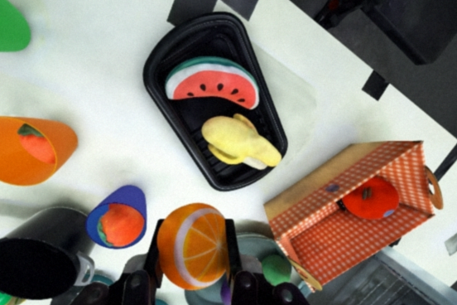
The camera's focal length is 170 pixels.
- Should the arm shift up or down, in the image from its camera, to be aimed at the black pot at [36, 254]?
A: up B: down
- B
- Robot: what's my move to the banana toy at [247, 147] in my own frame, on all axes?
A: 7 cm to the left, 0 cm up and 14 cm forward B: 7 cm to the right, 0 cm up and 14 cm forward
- B
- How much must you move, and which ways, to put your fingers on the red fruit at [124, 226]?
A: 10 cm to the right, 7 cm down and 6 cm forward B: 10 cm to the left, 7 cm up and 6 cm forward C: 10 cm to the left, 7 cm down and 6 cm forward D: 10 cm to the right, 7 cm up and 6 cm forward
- C
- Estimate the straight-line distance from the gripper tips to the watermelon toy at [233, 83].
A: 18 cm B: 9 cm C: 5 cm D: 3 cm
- A
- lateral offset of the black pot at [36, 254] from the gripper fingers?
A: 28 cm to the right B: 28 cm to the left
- B
